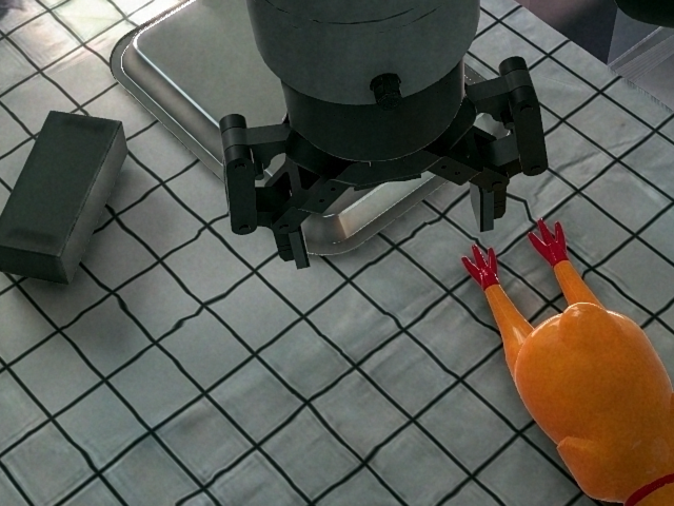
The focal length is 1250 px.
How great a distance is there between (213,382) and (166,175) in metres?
0.162

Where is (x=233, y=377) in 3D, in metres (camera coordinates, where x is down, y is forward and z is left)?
(0.074, 0.736, 0.061)

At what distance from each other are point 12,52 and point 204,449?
1.172ft

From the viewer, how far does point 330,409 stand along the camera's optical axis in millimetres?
720

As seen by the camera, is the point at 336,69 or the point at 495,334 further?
the point at 495,334

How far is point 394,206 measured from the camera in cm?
80.1

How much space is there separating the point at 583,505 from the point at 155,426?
0.245 metres

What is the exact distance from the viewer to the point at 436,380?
2.390 feet

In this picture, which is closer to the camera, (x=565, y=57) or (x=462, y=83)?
(x=462, y=83)

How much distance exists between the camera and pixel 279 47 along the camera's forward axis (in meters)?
0.451

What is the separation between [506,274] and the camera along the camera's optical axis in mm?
769

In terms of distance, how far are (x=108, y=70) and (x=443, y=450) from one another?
37.5 centimetres

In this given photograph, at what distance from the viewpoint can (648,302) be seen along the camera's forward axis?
2.477 ft

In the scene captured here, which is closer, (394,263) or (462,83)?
(462,83)

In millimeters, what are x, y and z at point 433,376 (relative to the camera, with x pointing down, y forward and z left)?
(72, 730, -56)

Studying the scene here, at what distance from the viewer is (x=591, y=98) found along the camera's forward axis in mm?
850

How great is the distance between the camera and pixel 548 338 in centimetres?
68.1
